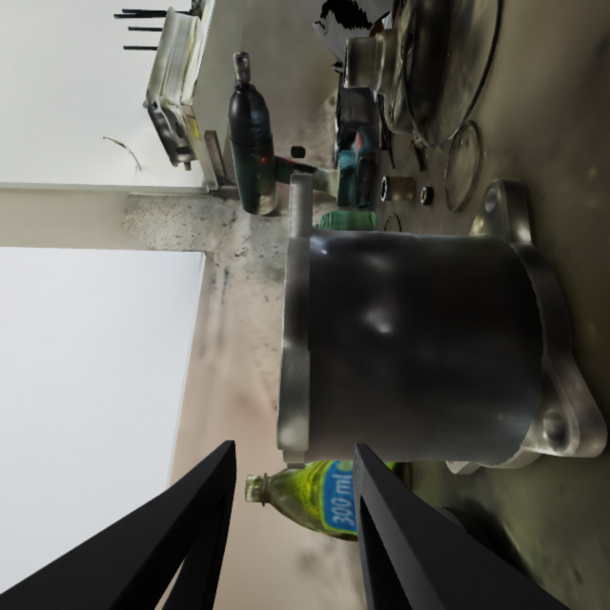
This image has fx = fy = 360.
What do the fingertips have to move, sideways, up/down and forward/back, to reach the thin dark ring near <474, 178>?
About 10.3 cm right, 8.4 cm up and 13.6 cm forward.

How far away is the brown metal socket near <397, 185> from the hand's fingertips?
My estimate: 28.7 cm.

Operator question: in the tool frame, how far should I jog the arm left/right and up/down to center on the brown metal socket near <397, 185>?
The sideways and vertical offset from the gripper's axis to the brown metal socket near <397, 185> is 8.8 cm right and 8.0 cm up.

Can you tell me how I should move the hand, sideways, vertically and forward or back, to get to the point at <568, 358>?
10.0 cm right, 2.0 cm up and 2.8 cm forward in the gripper frame.

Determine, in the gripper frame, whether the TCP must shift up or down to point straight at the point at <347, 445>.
In the gripper's frame, pointing straight at the point at <347, 445> requires the gripper to move down.

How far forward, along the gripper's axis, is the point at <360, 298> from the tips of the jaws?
Roughly 4.1 cm ahead of the tips.

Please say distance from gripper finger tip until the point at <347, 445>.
Close to 4.3 cm.

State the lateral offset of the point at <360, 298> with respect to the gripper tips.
Should be 2.5 cm right.

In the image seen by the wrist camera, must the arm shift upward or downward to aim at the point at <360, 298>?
I'd say up.

